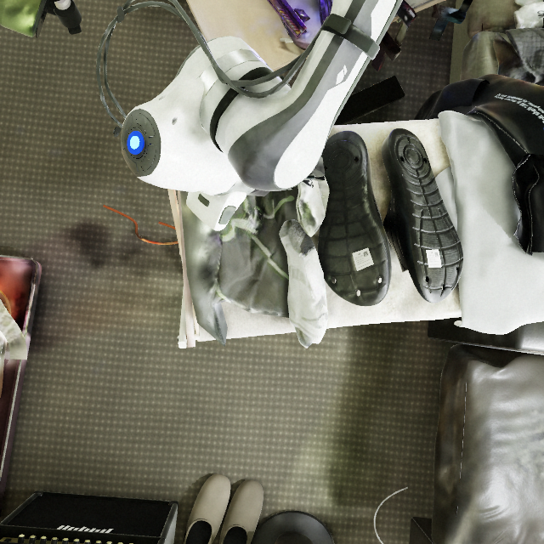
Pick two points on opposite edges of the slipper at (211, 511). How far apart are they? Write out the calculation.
True size ≈ 10.5 cm
Edge pixels: (193, 505), (223, 516)
Apparent size = √((223 − 193)² + (516 − 505)²) = 32 px
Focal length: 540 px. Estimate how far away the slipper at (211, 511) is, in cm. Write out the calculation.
Depth = focal length × true size / apparent size = 540 × 10.5 / 32 = 177.2 cm
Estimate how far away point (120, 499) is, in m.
1.825
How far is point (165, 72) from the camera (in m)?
1.986
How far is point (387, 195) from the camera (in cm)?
93.6
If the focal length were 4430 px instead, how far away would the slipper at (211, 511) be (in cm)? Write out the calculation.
Depth = focal length × true size / apparent size = 4430 × 10.5 / 32 = 1453.6 cm
